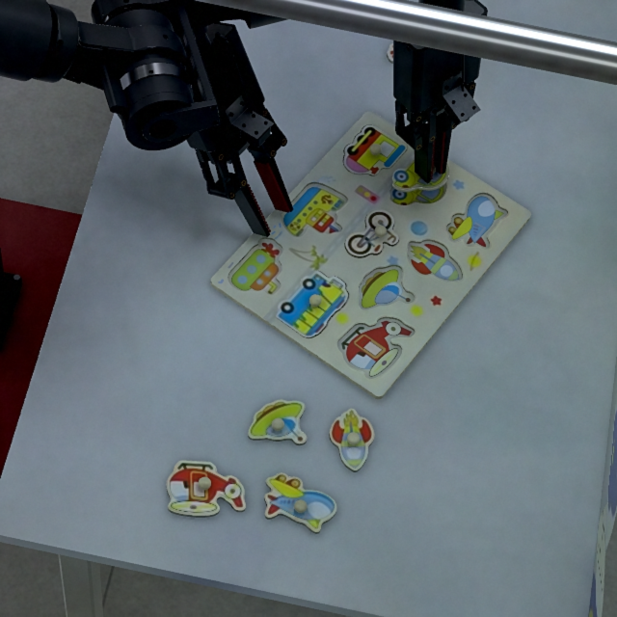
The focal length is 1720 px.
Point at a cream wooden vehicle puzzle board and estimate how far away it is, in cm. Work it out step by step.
Position in the image: (430, 245)
Endpoints: (295, 187), (451, 315)
Size in pixels = √((451 - 295)² + (315 - 187)²) = 202 px
Physical size ≈ 23.0 cm
Distance = focal length × physical size / size in pixels = 1720 × 23.0 / 202 = 195.8 cm
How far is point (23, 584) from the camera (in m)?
2.44
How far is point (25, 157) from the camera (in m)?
2.81
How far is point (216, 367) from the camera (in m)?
1.81
